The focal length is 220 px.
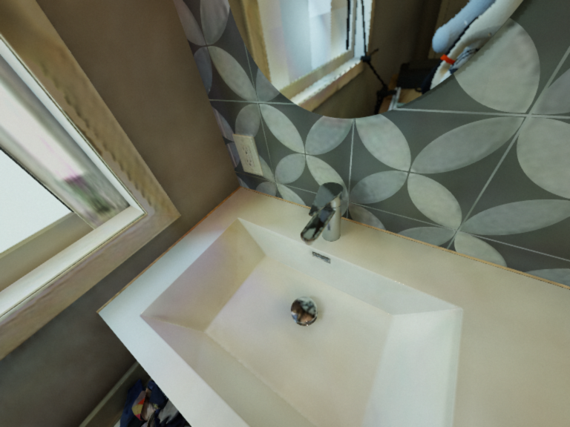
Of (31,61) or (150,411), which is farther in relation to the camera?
(150,411)

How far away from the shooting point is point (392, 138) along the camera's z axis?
1.256ft

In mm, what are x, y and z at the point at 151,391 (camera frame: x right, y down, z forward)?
(-331, 444, 536)

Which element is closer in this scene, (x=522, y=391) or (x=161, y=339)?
(x=522, y=391)

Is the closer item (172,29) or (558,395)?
(558,395)

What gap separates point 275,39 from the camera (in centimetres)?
36.7

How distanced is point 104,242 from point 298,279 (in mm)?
471

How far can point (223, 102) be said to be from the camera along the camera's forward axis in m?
0.55

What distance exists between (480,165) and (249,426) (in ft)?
1.74

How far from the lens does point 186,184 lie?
58.6 cm

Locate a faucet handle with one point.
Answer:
(323,197)

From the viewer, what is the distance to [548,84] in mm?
251

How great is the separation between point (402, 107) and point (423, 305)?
380 millimetres

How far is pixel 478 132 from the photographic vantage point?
31.3 centimetres

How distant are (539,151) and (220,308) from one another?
678mm

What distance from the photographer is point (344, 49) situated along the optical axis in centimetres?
32.3

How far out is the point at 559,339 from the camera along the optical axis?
336 mm

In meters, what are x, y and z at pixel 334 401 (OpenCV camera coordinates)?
(0.095, 0.362, 0.414)

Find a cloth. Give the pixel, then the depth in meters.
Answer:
[149, 408], 0.524 meters
